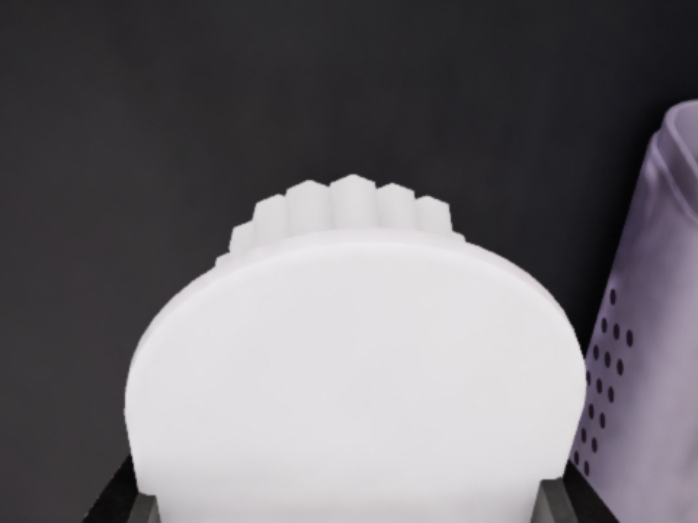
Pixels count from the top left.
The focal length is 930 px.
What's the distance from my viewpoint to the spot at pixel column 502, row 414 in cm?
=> 9.5
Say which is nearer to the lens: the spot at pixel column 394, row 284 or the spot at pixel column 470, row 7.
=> spot at pixel column 394, row 284
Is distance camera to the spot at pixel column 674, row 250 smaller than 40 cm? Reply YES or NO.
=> YES
